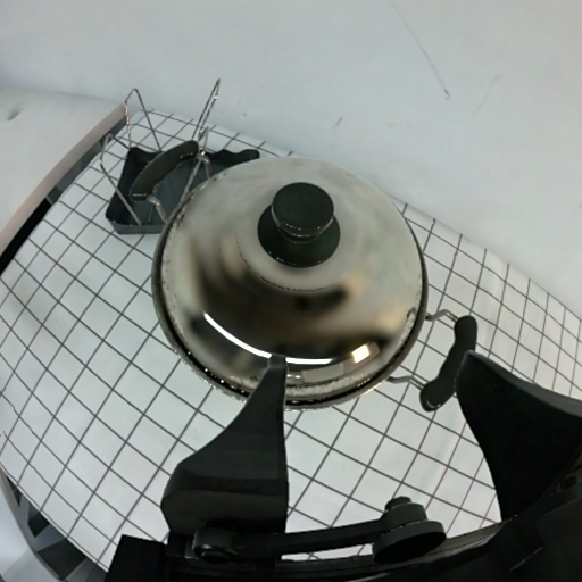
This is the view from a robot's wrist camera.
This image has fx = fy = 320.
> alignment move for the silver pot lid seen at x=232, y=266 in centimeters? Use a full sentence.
You point straight at the silver pot lid seen at x=232, y=266 after moving 6.8 centimetres to the left and 1.4 centimetres up.
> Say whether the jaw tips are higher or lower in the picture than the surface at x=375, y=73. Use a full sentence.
The jaw tips are lower in the picture.
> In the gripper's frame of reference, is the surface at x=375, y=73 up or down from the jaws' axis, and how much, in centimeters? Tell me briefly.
It's 19.4 centimetres up in the gripper's frame.
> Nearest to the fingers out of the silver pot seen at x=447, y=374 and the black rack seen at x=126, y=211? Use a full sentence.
Of the silver pot seen at x=447, y=374 and the black rack seen at x=126, y=211, the one with less distance to the fingertips is the silver pot.
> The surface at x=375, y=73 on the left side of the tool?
no
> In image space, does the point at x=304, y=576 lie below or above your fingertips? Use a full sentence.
The point at x=304, y=576 appears below the fingertips in the photo.
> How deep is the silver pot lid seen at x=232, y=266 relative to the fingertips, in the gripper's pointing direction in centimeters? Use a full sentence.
Projected onto the approach axis, the distance from the fingertips to the silver pot lid seen at x=232, y=266 comes to 9.4 centimetres.
